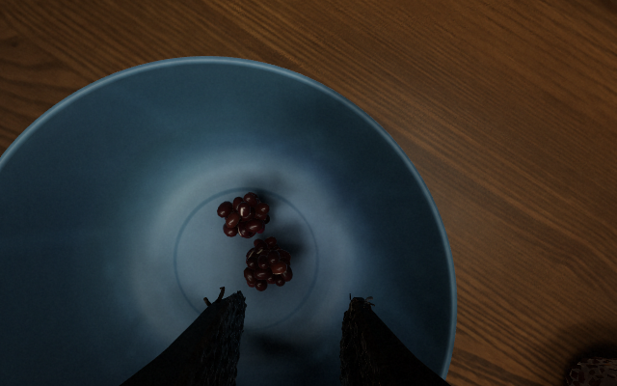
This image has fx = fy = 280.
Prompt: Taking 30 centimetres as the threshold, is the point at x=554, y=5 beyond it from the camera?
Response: no

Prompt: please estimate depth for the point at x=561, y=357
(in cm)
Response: The point at x=561, y=357 sits about 20.5 centimetres away.

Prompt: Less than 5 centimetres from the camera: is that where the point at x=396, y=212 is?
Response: no

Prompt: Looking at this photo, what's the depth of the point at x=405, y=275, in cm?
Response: Approximately 12.0 centimetres.

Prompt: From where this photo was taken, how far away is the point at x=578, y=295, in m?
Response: I'd say 0.205 metres.

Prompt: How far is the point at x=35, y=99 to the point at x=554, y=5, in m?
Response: It's about 0.373 metres.

